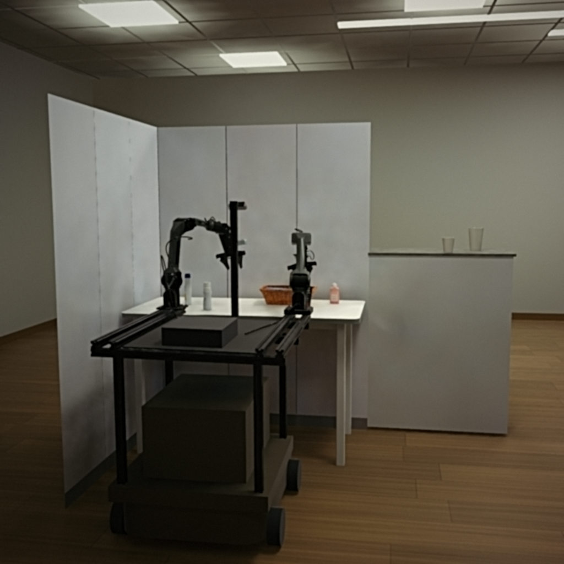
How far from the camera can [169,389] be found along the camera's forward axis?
276.1 centimetres

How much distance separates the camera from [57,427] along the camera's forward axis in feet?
12.75

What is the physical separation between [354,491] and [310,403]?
2.955 feet

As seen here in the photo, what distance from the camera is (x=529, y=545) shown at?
8.282 ft

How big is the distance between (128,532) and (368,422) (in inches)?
66.54

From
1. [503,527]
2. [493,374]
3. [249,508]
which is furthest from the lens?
[493,374]

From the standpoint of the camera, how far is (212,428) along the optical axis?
98.05 inches

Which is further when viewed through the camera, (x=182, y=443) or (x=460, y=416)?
(x=460, y=416)

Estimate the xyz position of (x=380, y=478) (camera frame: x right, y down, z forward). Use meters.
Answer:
(0.468, 0.928, 3.148)

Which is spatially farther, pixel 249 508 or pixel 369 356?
pixel 369 356

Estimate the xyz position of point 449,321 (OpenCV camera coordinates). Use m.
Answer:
(0.925, 0.220, 3.673)

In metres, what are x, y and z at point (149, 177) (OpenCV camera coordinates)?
(-0.741, -0.584, 3.722)

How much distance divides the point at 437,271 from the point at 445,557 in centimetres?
163.5

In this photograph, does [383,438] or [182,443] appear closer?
[182,443]

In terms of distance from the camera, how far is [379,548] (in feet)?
8.22

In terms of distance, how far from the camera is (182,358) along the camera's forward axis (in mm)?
2398

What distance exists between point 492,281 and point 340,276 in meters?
0.82

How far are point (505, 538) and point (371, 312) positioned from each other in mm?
1470

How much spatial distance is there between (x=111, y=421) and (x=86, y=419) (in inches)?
10.76

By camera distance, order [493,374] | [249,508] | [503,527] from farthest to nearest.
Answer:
[493,374] > [503,527] > [249,508]

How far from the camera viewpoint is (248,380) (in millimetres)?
2884

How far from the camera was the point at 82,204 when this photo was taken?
2.95m

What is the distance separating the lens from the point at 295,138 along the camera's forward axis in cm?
369.7
